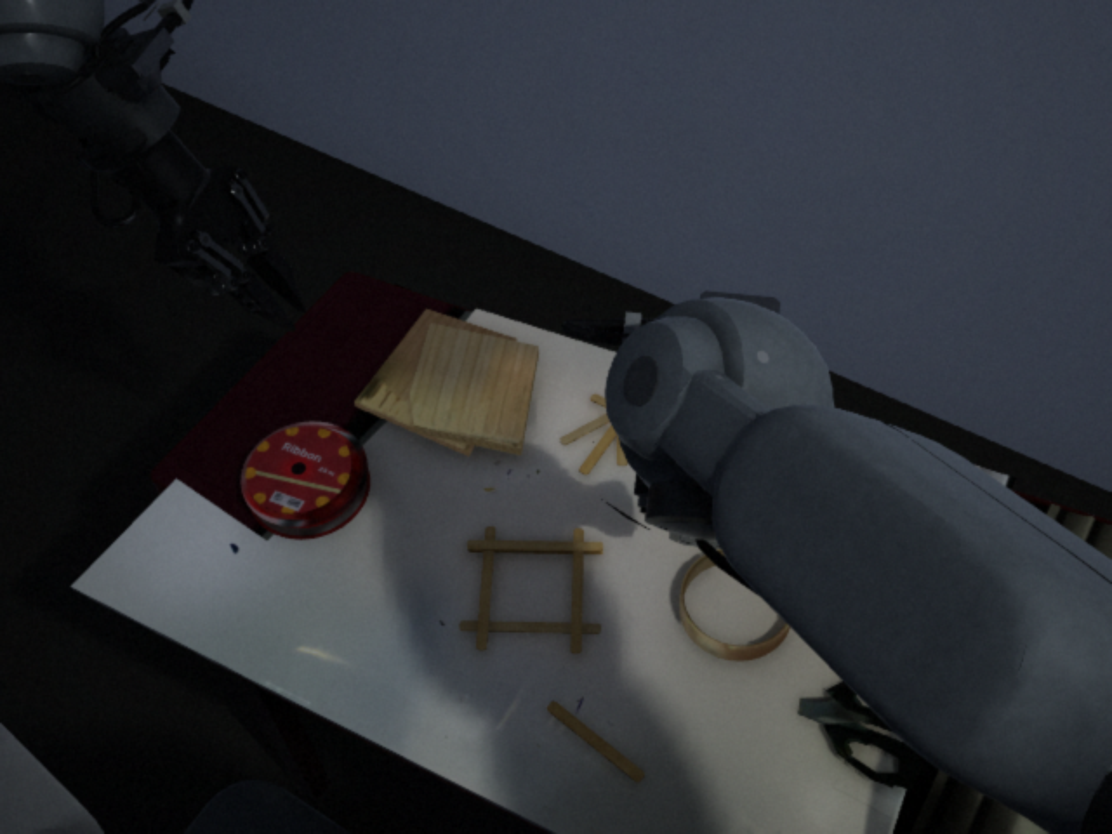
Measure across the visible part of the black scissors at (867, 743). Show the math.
Real size ≈ 9.1 cm
Edge pixels: (819, 696), (911, 786)
Size in the image = sqrt((911 - 819)^2 + (786 - 696)^2) = 129 px
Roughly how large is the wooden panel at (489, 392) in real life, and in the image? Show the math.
Real size ≈ 11.0 cm
Edge pixels: (415, 376), (531, 401)
Size in the image = sqrt((531 - 415)^2 + (401 - 376)^2) = 119 px
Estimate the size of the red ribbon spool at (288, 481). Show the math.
Real size ≈ 10.9 cm
Edge pixels: (241, 481), (370, 481)
Size in the image = 370 - 241 = 129 px
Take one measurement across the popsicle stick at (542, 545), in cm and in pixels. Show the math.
Real size ≈ 11.2 cm
Edge pixels: (467, 544), (602, 546)
Size in the image = sqrt((602 - 467)^2 + (546 - 544)^2) = 135 px
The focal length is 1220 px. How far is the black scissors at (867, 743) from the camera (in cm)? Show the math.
Depth = focal length * real size / size in the image = 1220 * 9.1 / 129 = 86.1 cm
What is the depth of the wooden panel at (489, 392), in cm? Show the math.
Depth = focal length * real size / size in the image = 1220 * 11.0 / 119 = 112.8 cm
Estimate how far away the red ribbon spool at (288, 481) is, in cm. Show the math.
Depth = focal length * real size / size in the image = 1220 * 10.9 / 129 = 103.1 cm
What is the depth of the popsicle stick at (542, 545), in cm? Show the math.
Depth = focal length * real size / size in the image = 1220 * 11.2 / 135 = 101.2 cm
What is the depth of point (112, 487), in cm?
191.1
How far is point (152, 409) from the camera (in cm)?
200.2
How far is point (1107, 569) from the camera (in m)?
0.40
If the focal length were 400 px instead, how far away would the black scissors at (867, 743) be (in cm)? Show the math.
Depth = focal length * real size / size in the image = 400 * 9.1 / 129 = 28.2 cm
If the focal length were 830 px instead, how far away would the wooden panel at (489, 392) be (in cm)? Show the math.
Depth = focal length * real size / size in the image = 830 * 11.0 / 119 = 76.7 cm
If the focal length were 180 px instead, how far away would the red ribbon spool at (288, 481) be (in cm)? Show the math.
Depth = focal length * real size / size in the image = 180 * 10.9 / 129 = 15.2 cm
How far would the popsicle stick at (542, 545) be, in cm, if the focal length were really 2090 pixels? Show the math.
Depth = focal length * real size / size in the image = 2090 * 11.2 / 135 = 173.4 cm
